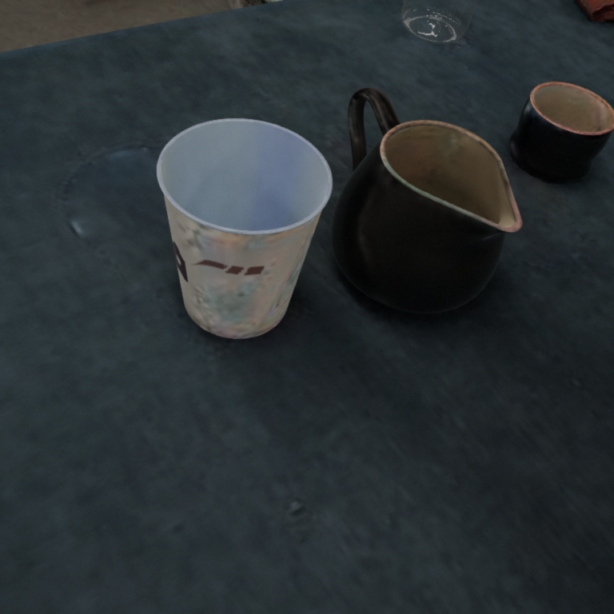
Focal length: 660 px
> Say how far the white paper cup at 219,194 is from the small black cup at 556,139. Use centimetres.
22.2
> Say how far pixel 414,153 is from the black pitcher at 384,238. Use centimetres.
7.2
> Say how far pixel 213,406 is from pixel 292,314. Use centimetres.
6.6
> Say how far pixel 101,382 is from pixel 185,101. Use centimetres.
21.8
